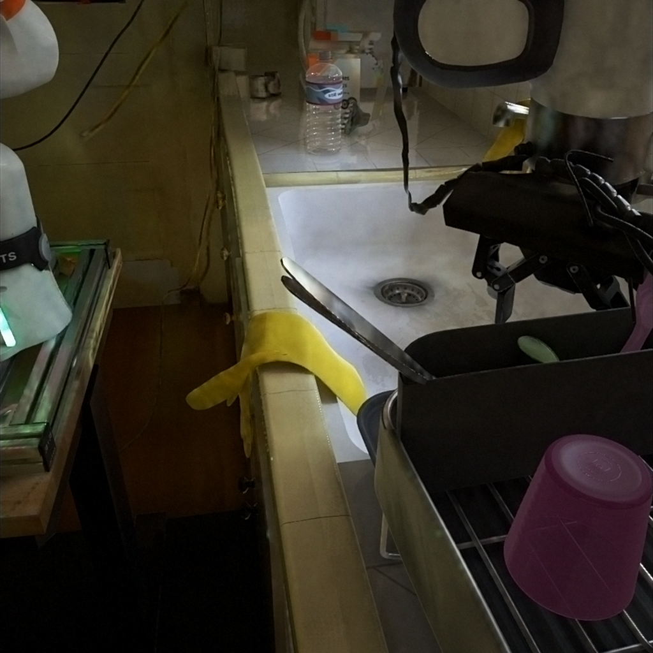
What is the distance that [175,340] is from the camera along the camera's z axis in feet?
7.619

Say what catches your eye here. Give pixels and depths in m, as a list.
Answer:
- plastic water bottle (317, 113): 1.205 m
- table knife (414, 371): 0.362 m
- dish drying rack (442, 606): 0.325 m
- yellow glove (301, 345): 0.646 m
- green spoon (532, 344): 0.418 m
- purple cup (583, 482): 0.334 m

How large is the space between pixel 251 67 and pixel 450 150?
0.999 m

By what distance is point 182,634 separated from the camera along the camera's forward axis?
1.357 meters

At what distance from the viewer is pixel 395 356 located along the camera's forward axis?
356 mm

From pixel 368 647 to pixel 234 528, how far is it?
128.0 cm

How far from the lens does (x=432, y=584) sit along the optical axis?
336mm

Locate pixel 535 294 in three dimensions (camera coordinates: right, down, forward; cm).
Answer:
(35.2, -5.4, 105.7)

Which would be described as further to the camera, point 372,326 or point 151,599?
point 151,599

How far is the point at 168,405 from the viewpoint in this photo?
6.587ft

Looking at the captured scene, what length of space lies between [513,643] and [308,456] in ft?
0.715

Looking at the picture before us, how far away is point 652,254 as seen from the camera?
0.376 meters

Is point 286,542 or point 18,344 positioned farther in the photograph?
point 18,344

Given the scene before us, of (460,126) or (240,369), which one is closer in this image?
(240,369)

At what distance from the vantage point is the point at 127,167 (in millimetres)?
2212

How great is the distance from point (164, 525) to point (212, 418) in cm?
53.0

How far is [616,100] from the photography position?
0.383 metres

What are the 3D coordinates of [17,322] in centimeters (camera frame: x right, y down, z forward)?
(-37.8, -0.4, 76.6)
